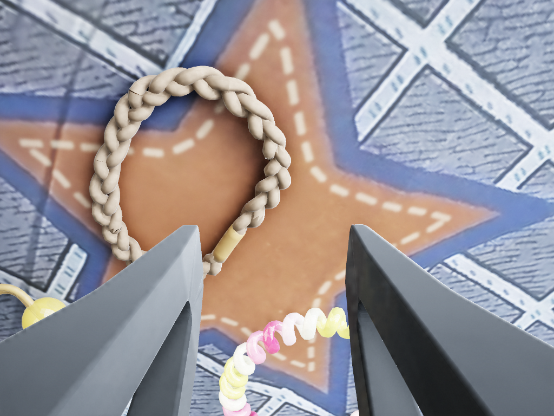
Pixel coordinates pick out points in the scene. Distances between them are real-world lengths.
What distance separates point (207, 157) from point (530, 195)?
3.41 inches

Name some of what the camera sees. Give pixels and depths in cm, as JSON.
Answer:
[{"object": "braided hair tie", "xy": [205, 84], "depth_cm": 11.2}]

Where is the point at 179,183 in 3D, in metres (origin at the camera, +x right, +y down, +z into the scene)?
(-0.025, -0.006, 0.131)

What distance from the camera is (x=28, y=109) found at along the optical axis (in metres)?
0.12

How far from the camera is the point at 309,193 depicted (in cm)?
13.5

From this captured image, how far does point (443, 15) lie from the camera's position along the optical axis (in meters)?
0.11

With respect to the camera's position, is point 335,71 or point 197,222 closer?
point 335,71

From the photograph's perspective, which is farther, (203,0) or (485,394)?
(203,0)

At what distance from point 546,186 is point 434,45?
52 millimetres

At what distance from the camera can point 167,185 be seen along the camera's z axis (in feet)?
0.43

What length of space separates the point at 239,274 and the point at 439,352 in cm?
10.5

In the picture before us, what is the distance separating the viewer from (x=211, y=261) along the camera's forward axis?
141 millimetres

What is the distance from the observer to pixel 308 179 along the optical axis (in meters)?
0.13

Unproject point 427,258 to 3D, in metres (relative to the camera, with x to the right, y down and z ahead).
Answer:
(0.044, 0.015, 0.148)

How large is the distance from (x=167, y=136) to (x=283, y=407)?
114 mm

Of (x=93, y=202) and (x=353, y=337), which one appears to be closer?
(x=353, y=337)

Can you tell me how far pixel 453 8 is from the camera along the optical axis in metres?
0.11

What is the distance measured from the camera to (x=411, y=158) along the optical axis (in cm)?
12.8
